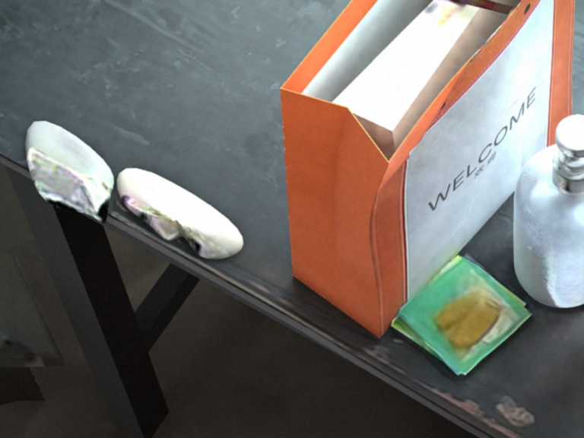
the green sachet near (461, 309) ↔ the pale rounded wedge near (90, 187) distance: 0.3 meters.
